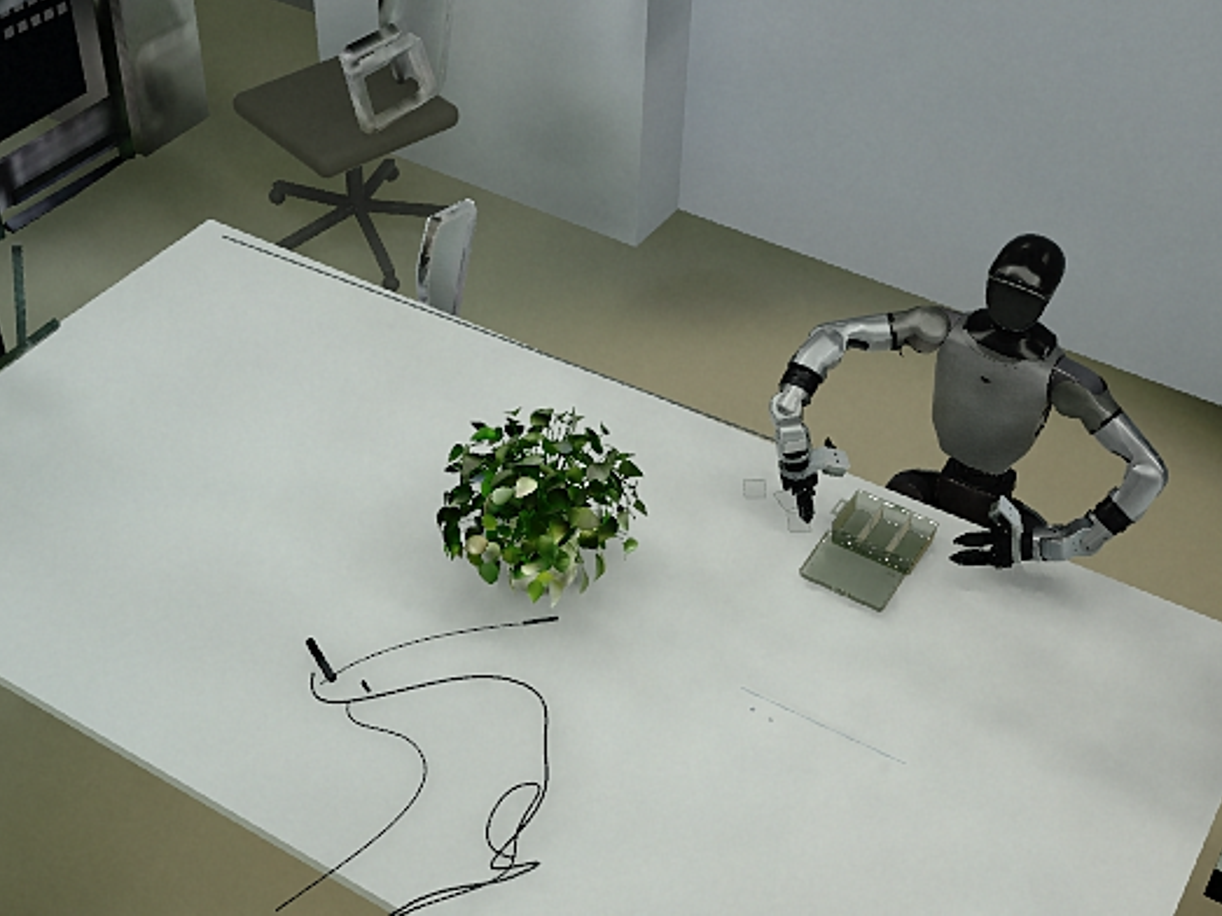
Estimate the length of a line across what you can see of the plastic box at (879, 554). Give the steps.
Physical span ≈ 15.8 cm
Edges: (830, 530), (911, 570)
Apparent span = √((911 - 830)² + (570 - 530)²) = 90 px
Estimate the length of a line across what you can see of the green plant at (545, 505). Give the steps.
Physical span ≈ 28.5 cm
Edges: (465, 445), (602, 548)
Apparent span = √((602 - 465)² + (548 - 445)²) = 171 px
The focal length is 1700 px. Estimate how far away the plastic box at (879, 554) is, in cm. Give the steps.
Depth = focal length × physical span / apparent span = 1700 × 15.8 / 90 = 298.4 cm
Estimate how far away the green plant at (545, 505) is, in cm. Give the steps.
Depth = focal length × physical span / apparent span = 1700 × 28.5 / 171 = 283.3 cm
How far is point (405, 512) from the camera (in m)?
3.095
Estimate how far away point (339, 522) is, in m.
3.073
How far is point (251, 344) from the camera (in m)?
3.454
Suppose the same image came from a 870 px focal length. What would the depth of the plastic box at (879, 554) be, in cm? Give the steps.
Depth = focal length × physical span / apparent span = 870 × 15.8 / 90 = 152.7 cm
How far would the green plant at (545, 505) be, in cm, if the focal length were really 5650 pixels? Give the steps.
Depth = focal length × physical span / apparent span = 5650 × 28.5 / 171 = 941.7 cm
